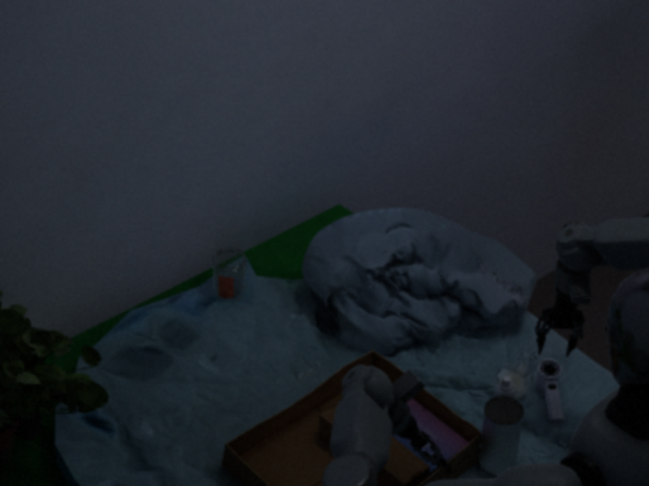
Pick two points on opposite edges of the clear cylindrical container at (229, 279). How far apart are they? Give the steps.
Physical span ≈ 12.2 cm
Opposite edges: (229, 247), (229, 298)
Span in pixels = 298 - 247 = 51 px
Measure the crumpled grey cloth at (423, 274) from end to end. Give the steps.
Physical span ≈ 51.3 cm
Opposite edges: (311, 297), (515, 256)
Span in pixels = sqrt((515 - 311)^2 + (297 - 256)^2) = 208 px
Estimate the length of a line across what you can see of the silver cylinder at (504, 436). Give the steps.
Physical span ≈ 8.2 cm
Opposite edges: (481, 433), (519, 438)
Span in pixels = sqrt((519 - 481)^2 + (438 - 433)^2) = 38 px
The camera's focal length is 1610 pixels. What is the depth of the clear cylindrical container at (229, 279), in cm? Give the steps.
Depth = focal length * physical span / span in pixels = 1610 * 12.2 / 51 = 385.1 cm
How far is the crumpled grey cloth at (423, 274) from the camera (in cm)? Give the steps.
Depth = focal length * physical span / span in pixels = 1610 * 51.3 / 208 = 397.1 cm
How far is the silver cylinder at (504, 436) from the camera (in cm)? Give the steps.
Depth = focal length * physical span / span in pixels = 1610 * 8.2 / 38 = 347.4 cm
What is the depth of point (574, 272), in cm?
341.6
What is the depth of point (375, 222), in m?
3.828
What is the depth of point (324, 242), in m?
3.793
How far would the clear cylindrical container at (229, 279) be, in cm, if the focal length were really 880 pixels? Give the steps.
Depth = focal length * physical span / span in pixels = 880 * 12.2 / 51 = 210.5 cm
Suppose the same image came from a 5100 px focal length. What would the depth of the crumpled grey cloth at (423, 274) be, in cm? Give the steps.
Depth = focal length * physical span / span in pixels = 5100 * 51.3 / 208 = 1257.8 cm
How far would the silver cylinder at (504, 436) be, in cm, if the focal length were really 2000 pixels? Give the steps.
Depth = focal length * physical span / span in pixels = 2000 * 8.2 / 38 = 431.6 cm
